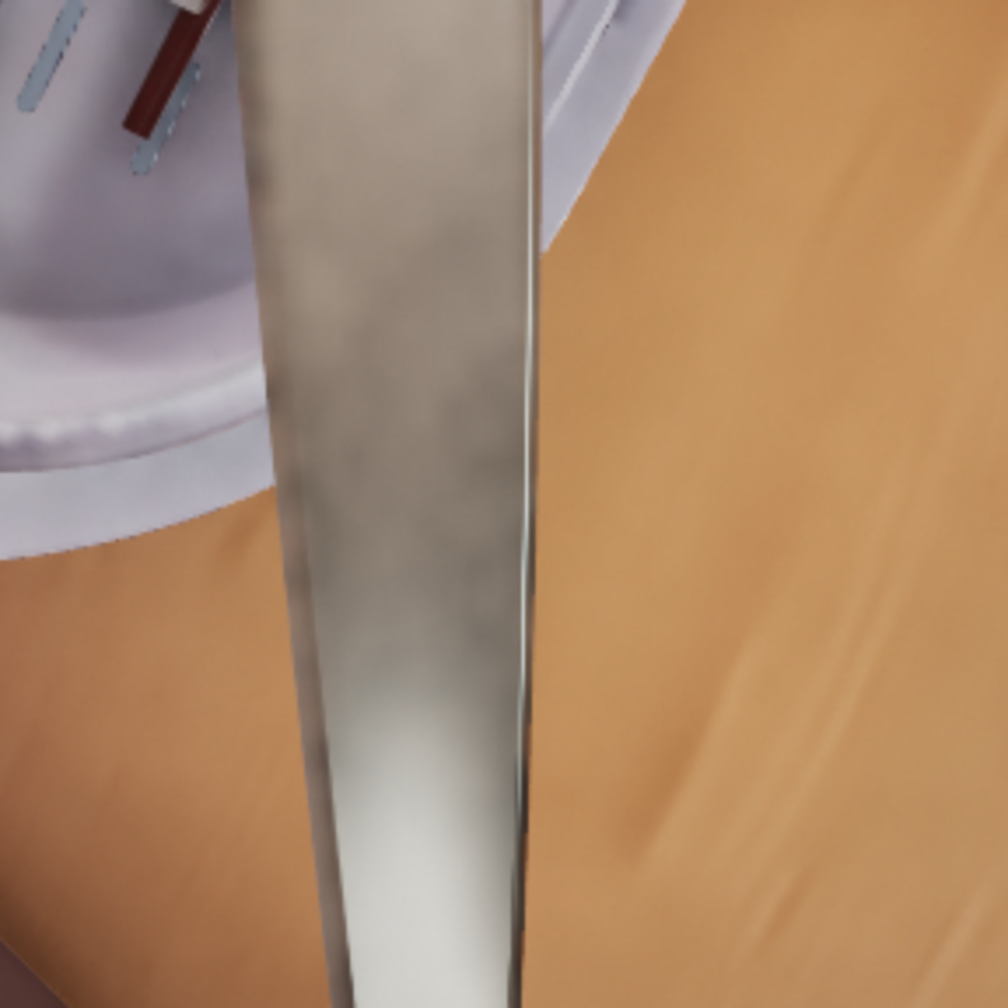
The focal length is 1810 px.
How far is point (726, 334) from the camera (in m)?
0.238
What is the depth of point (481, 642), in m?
0.080
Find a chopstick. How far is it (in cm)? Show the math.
Position in the image: (152, 99)
Opposite edges: (136, 132), (195, 14)
Apparent span = sqrt((195 - 136)**2 + (132 - 14)**2) = 132 px
Actual span ~ 1.4 cm
Depth = focal length * actual span / apparent span = 1810 * 1.4 / 132 = 19.2 cm
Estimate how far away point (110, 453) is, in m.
0.154
